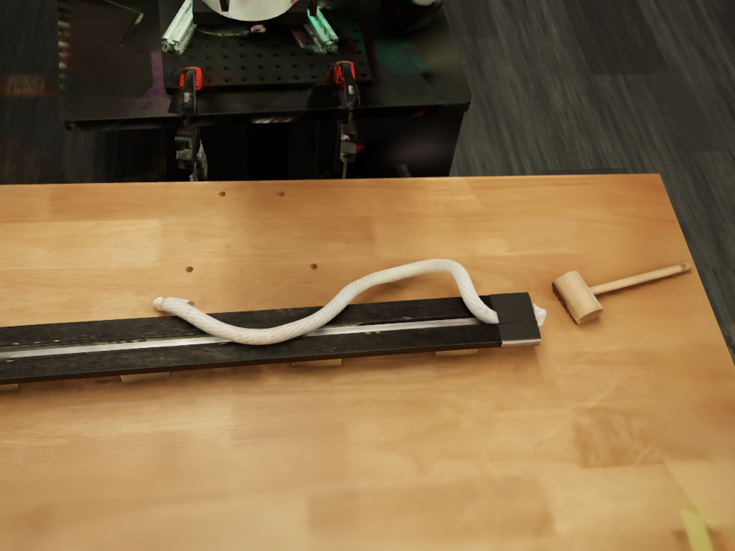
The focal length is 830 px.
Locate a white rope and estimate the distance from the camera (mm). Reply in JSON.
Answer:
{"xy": [332, 310], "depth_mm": 953}

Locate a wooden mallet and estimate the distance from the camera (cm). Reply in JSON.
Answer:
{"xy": [578, 308], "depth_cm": 104.7}

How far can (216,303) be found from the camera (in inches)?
40.82

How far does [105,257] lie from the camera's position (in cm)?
106.3

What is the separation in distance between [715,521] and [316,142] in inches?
31.94

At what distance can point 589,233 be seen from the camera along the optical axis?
1151 mm

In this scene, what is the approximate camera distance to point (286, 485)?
0.908m

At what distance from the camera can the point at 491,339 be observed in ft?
3.192

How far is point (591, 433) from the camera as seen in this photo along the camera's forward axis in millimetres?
973

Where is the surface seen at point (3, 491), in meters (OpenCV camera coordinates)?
(-0.387, 0.230, 0.879)

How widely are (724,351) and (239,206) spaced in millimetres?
665

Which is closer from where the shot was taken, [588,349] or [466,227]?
[588,349]

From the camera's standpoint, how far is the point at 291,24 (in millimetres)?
1254

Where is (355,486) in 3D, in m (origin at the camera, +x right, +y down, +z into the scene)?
(-0.013, 0.234, 0.913)

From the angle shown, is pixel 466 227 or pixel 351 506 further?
pixel 466 227

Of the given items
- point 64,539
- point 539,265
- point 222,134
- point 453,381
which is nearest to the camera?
point 64,539

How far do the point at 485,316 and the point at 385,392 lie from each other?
15.0cm

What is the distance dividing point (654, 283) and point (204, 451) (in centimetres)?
62.6

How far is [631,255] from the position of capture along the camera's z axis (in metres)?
1.135
